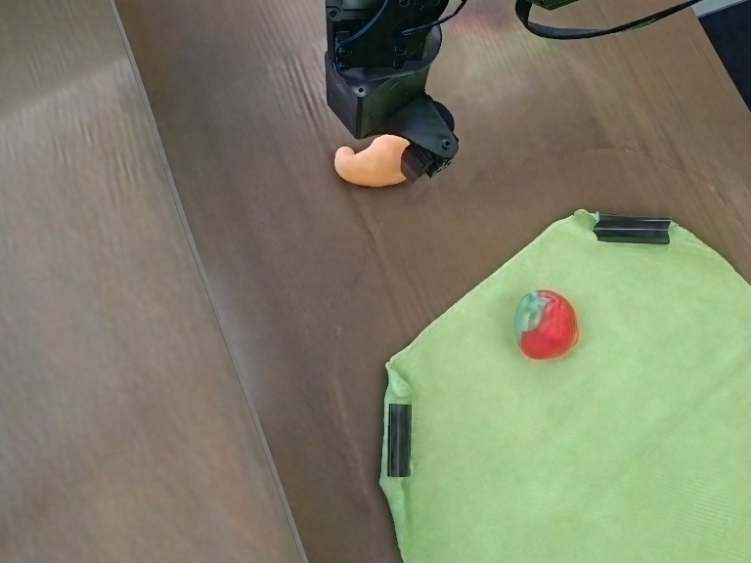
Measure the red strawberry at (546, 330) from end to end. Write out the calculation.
Physical size ≈ 4.4 cm
Opposite edges: (539, 289), (551, 358)
Apparent size = √((551 − 539)² + (358 − 289)²) = 70 px
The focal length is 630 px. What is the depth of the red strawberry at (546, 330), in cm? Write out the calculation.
Distance = focal length × physical size ÷ apparent size = 630 × 4.4 ÷ 70 = 39.6 cm
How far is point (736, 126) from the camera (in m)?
0.45
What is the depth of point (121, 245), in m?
0.29
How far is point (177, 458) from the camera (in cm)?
27.4
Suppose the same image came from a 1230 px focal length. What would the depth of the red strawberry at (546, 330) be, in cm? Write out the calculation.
Distance = focal length × physical size ÷ apparent size = 1230 × 4.4 ÷ 70 = 77.3 cm
